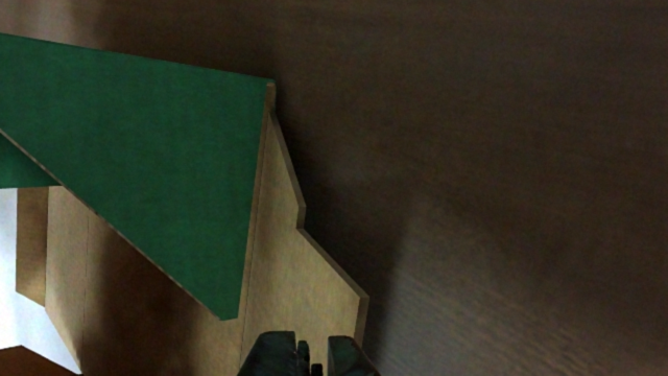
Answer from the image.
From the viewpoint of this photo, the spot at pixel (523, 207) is five inches away.
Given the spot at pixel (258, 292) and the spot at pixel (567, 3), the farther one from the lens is the spot at pixel (258, 292).
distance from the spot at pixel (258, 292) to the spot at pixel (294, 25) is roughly four inches
